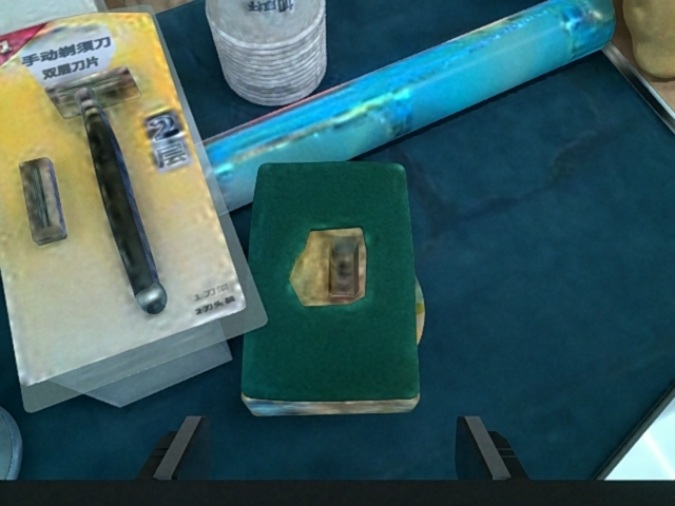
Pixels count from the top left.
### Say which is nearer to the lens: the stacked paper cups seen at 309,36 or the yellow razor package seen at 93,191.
yellow razor package

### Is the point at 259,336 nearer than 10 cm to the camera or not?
No

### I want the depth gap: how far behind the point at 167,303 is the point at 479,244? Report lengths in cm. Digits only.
10.2

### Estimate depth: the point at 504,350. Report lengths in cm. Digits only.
29.7

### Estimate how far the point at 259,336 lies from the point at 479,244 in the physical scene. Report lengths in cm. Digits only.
16.2

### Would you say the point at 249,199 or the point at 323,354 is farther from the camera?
point at 249,199

